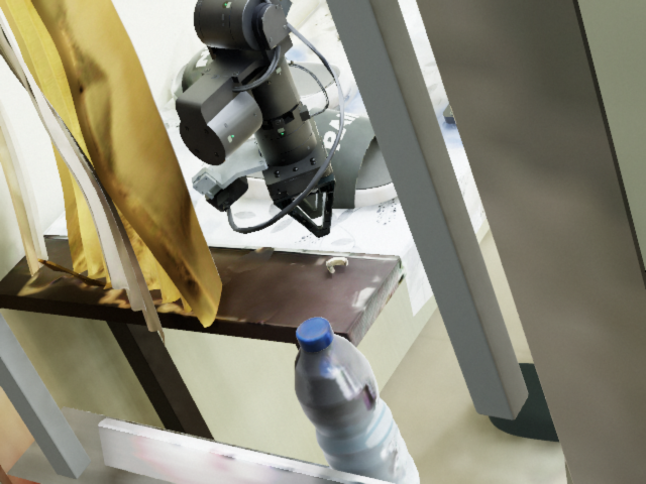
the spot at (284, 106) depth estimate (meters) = 1.34
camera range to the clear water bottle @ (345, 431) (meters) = 1.38
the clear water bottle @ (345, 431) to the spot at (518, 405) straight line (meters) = 0.33
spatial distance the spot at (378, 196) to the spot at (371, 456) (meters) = 0.30
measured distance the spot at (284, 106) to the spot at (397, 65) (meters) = 0.46
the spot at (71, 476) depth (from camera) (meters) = 1.58
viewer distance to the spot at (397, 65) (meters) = 0.89
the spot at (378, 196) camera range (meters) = 1.53
